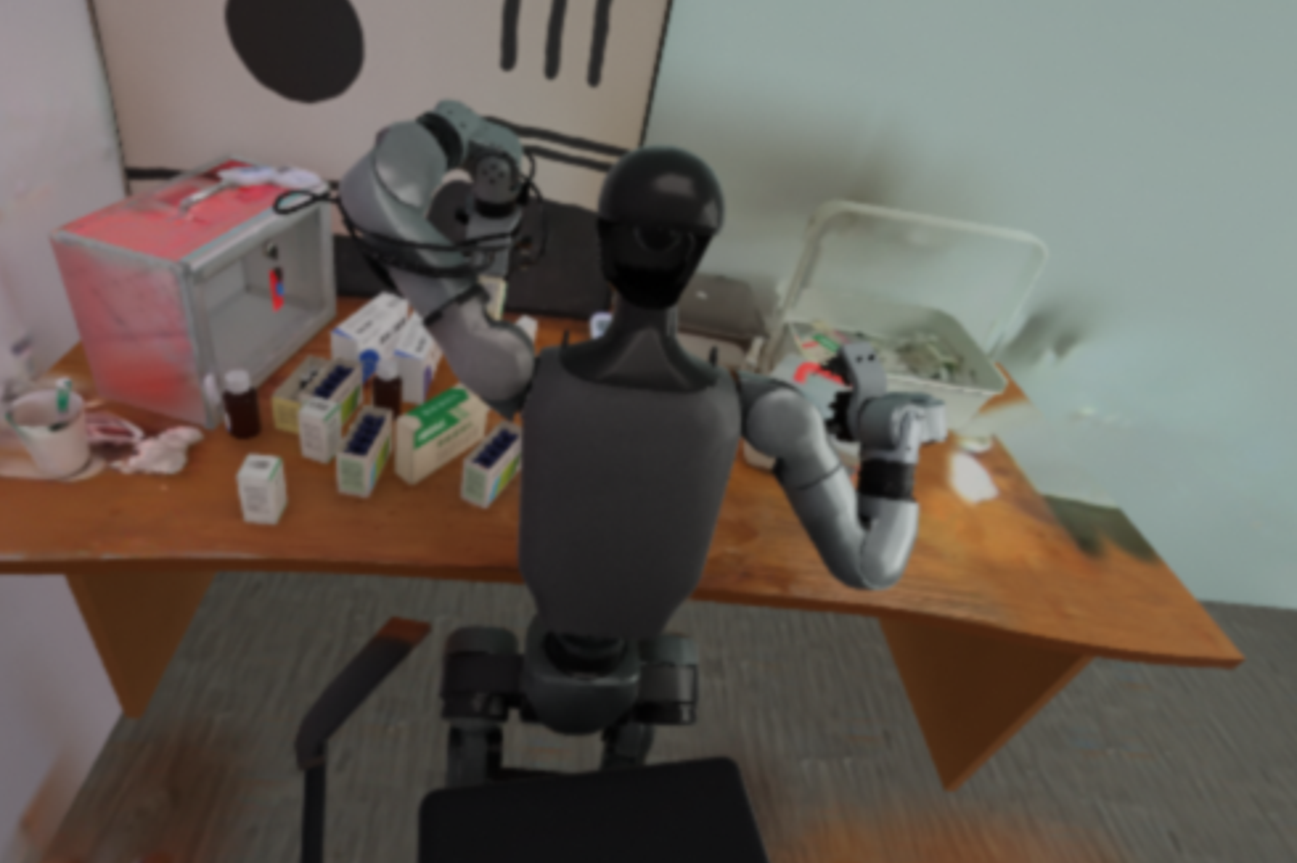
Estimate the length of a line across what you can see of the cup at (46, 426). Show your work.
Real size ≈ 10.4 cm
Opposite edges: (42, 389), (52, 473)
Apparent size = √((52 - 42)² + (473 - 389)²) = 85 px
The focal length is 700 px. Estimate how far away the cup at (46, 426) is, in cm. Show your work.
Distance from the camera = focal length × real size / apparent size = 700 × 10.4 / 85 = 85.6 cm
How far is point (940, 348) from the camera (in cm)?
148.6
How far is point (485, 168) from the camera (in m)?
0.75
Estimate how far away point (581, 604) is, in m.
0.71
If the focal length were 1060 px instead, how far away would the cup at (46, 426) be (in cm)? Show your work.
Distance from the camera = focal length × real size / apparent size = 1060 × 10.4 / 85 = 129.7 cm
